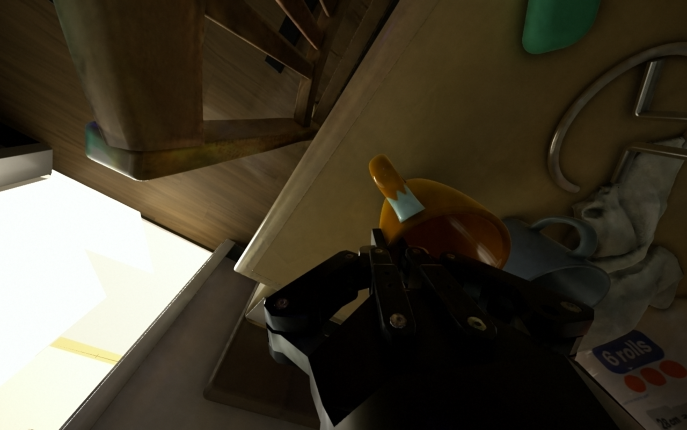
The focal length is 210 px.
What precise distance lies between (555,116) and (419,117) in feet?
0.432

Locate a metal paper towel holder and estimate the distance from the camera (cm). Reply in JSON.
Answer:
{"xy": [561, 181], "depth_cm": 22.4}

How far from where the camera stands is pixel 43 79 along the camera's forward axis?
0.862 m

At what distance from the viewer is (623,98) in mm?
192

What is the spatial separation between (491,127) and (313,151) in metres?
0.184

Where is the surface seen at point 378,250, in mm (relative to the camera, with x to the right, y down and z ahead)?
(21, 21, 122)

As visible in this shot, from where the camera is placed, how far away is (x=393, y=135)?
21.3 centimetres

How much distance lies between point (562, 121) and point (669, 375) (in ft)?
1.365

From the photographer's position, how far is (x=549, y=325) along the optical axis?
7.5 cm

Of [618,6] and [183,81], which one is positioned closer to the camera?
[183,81]

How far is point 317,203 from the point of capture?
25.3 cm

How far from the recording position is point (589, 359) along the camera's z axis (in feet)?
1.194

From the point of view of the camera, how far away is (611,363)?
1.117 feet

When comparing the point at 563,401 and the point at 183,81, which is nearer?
the point at 563,401

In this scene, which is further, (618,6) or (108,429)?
(108,429)

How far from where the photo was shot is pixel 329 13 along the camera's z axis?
0.315m

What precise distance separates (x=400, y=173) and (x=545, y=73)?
5.87 inches

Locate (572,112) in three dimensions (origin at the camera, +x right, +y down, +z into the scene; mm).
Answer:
(214, -96, 192)
